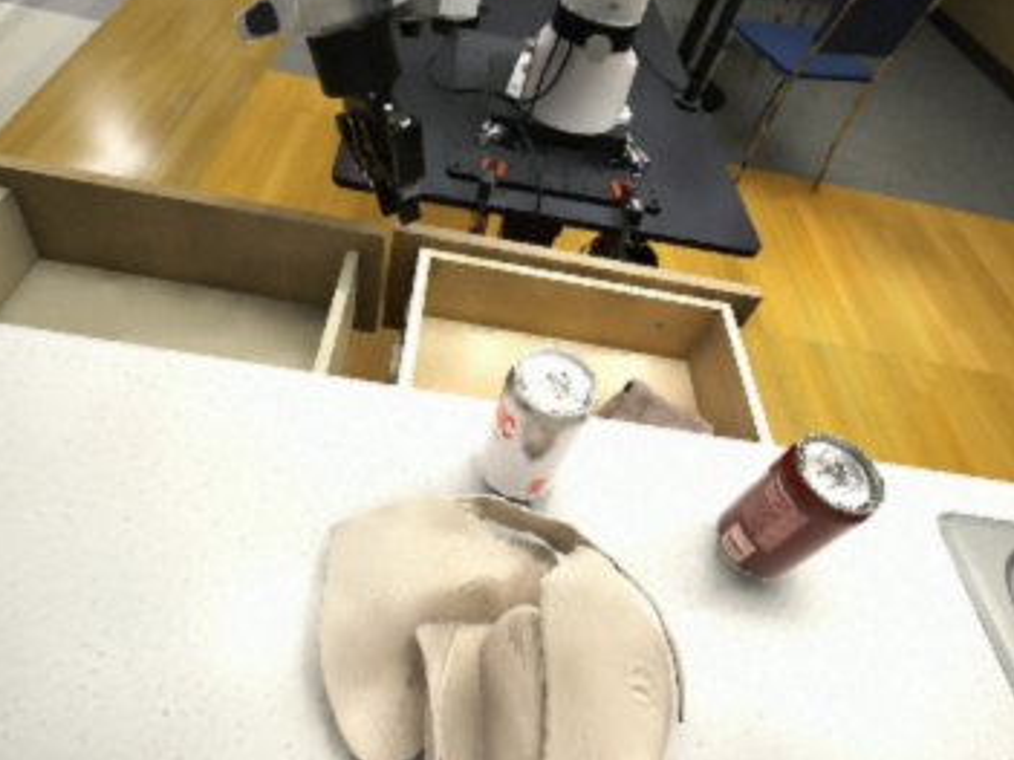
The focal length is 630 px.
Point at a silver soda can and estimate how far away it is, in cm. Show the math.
Position in the image: (559, 385)
Endpoints: (497, 403), (574, 442)
Size in pixels = sqrt((574 - 497)^2 + (442 - 403)^2) = 86 px
Actual size ≈ 5.3 cm
Distance from the camera = focal length * actual size / size in pixels = 630 * 5.3 / 86 = 38.8 cm
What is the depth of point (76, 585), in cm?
35.9
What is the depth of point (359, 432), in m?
0.459
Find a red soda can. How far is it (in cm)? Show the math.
Position in the image: (793, 515)
Endpoints: (725, 556), (866, 456)
Size in pixels = sqrt((866 - 725)^2 + (556 - 456)^2) = 173 px
Actual size ≈ 11.1 cm
Distance from the camera = focal length * actual size / size in pixels = 630 * 11.1 / 173 = 40.4 cm
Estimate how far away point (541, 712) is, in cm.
30.8
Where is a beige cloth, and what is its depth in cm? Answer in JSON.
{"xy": [429, 663], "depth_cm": 33.0}
